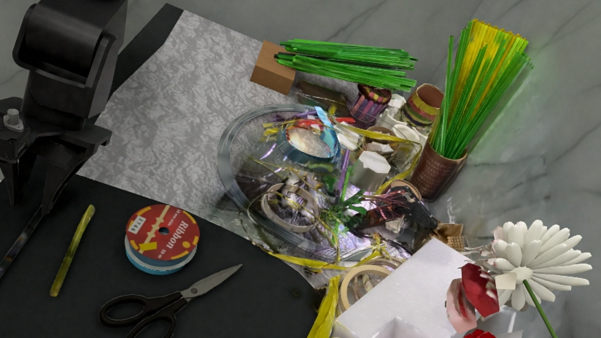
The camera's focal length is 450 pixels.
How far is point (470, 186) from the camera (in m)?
0.709
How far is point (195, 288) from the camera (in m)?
0.489
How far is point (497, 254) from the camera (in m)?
0.366
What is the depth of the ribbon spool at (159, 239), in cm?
49.3
